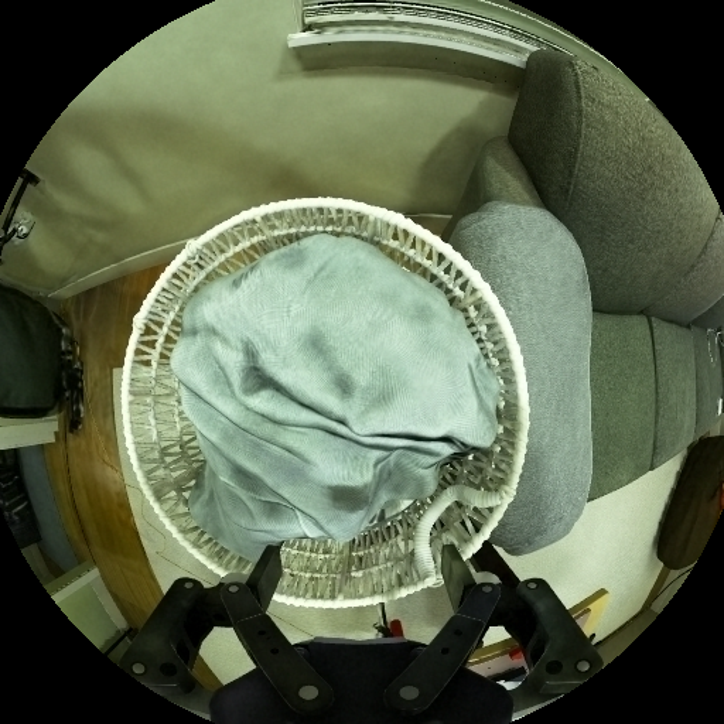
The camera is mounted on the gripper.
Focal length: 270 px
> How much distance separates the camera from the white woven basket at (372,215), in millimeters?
281 mm.
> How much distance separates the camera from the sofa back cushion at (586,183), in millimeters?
264 mm.
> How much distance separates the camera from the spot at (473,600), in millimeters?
67 mm.
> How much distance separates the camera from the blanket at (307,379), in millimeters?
234 mm.
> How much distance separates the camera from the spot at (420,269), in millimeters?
354 mm.
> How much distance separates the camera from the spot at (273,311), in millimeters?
254 mm.
